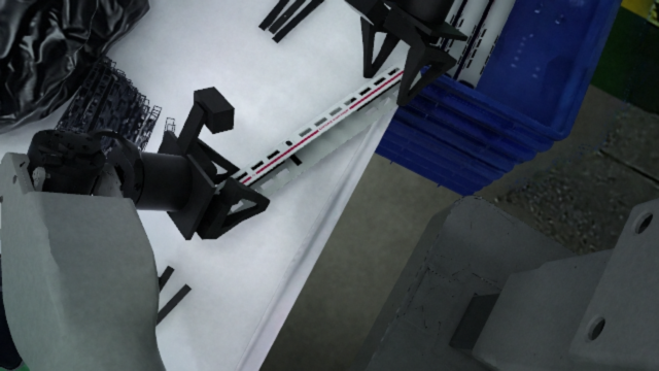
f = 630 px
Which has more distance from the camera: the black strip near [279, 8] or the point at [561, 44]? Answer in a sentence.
Seen from the camera, of the point at [561, 44] and the black strip near [279, 8] the further one is the point at [561, 44].

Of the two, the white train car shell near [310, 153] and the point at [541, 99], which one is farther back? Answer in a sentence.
Measured from the camera, the farther of the white train car shell near [310, 153] and the point at [541, 99] is the point at [541, 99].

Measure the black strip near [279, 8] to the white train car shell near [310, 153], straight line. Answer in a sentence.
A string stretched from the black strip near [279, 8] to the white train car shell near [310, 153] would measure 19.0 cm.

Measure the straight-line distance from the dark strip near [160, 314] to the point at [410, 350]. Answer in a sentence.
distance from the dark strip near [160, 314] to the point at [410, 350] is roughly 70.5 cm

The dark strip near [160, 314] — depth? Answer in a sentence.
The distance between the lens and the dark strip near [160, 314] is 69.9 cm.

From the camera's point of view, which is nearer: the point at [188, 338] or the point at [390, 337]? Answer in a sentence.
For the point at [188, 338] versus the point at [390, 337], closer to the camera is the point at [188, 338].

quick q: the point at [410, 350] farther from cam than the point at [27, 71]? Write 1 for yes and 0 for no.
1

